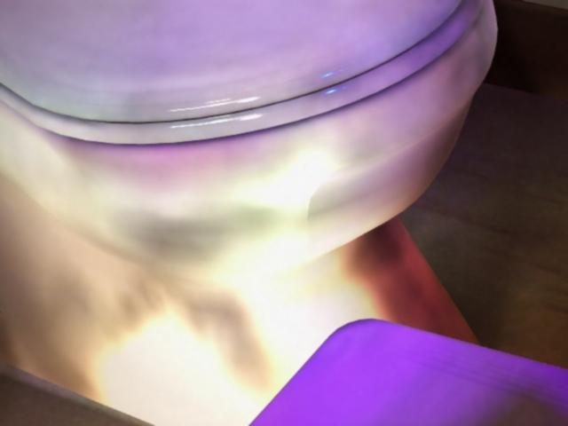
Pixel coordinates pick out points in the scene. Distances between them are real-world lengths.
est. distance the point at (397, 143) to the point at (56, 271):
0.45 m
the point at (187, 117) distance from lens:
1.36 m
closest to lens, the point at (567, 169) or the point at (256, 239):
the point at (256, 239)
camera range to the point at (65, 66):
1.42 m
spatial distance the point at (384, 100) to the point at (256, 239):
0.17 m
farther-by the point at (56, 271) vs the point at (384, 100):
0.37 m
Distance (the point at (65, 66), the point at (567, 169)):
0.67 m
